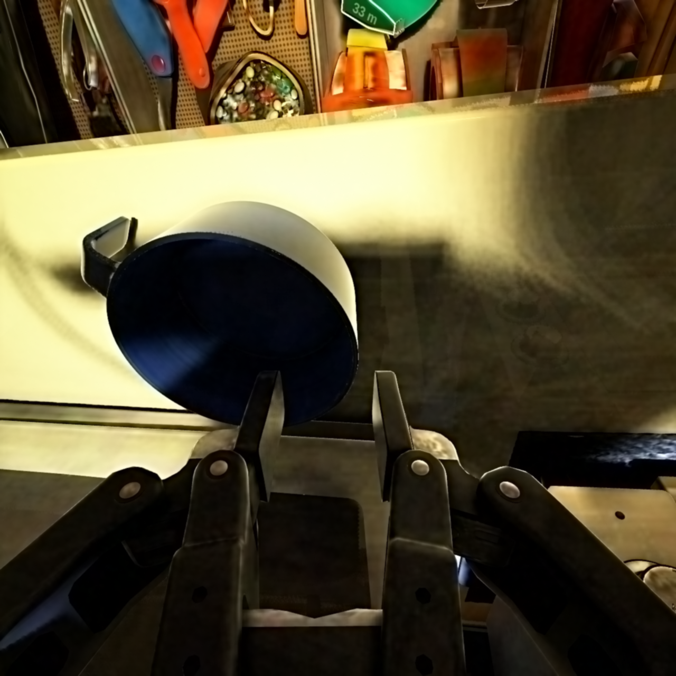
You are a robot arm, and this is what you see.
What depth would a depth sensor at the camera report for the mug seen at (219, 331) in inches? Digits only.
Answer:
8.5
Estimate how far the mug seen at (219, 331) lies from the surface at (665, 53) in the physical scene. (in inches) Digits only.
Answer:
12.8
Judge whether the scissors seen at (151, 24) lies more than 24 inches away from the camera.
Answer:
no
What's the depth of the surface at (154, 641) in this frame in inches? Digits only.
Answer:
6.0
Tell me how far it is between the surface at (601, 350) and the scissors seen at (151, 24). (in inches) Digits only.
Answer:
14.7
